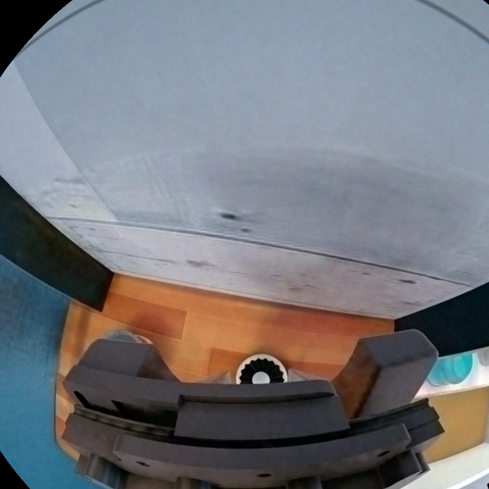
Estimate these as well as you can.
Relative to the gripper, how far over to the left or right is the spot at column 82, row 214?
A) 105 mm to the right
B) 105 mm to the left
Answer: B
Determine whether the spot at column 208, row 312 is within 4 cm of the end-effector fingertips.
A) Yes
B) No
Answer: B
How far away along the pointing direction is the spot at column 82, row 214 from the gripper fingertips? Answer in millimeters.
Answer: 11 mm
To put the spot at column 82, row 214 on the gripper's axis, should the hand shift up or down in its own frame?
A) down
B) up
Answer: B
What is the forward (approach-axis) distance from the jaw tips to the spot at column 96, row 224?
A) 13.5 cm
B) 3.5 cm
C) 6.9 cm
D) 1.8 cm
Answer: D
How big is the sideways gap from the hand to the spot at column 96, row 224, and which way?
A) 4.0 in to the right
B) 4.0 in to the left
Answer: B
